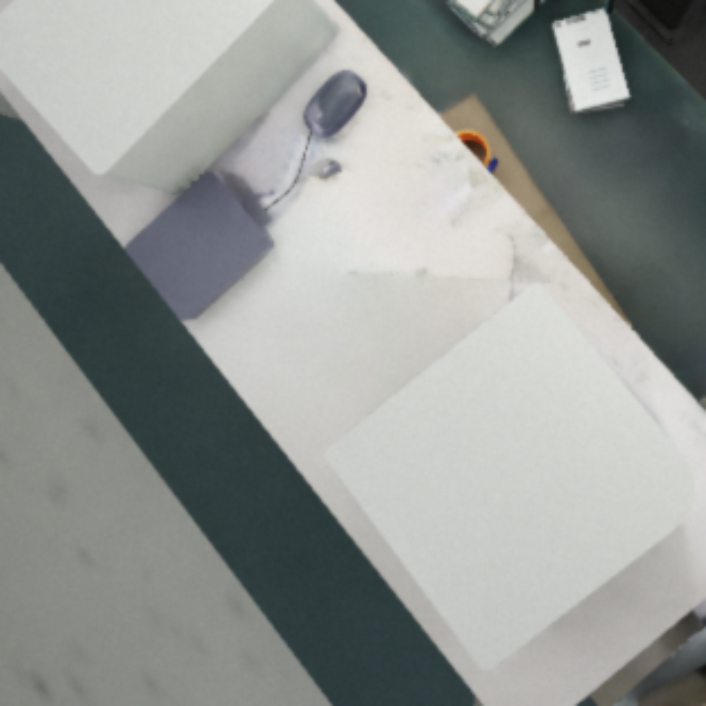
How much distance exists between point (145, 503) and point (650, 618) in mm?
1512

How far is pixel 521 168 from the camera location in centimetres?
127.0

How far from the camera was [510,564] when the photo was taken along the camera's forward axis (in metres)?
0.818

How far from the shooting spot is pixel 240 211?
102.1cm

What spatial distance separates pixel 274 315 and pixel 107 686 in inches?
62.76

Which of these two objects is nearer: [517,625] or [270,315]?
[517,625]

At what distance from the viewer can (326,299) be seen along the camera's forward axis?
3.411 feet

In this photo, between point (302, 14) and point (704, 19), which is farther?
point (704, 19)

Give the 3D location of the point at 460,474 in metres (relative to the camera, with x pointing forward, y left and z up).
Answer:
(0.821, -0.103, -0.110)

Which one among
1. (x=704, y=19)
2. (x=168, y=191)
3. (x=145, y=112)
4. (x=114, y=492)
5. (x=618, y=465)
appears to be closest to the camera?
(x=618, y=465)

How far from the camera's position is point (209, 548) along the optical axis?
2211 millimetres

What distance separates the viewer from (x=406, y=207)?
3.313 ft

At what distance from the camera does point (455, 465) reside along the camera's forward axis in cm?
82.1

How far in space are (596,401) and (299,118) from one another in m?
0.510

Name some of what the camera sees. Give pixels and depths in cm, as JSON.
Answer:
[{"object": "white case", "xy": [498, 471], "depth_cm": 81.3}]

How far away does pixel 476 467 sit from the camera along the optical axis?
0.817 metres

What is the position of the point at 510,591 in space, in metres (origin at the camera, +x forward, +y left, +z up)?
(0.821, -0.147, -0.216)

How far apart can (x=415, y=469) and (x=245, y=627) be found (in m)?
1.516
